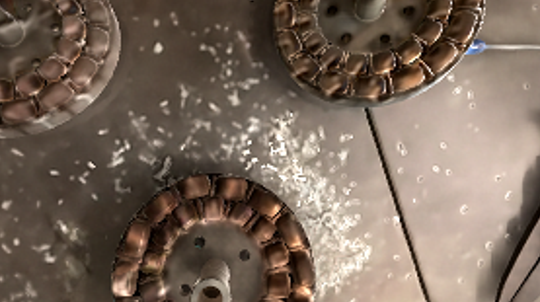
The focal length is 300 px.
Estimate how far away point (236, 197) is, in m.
0.213
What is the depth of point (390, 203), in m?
0.251
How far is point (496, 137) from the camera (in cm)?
25.2
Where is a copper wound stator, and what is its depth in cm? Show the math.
Location: (170, 256)
Opposite edges: (111, 282), (315, 282)
Apparent span = 315 - 111 = 204 px
Physical span ≈ 13.2 cm
Distance = focal length * physical span / apparent span = 300 * 13.2 / 204 = 19.4 cm
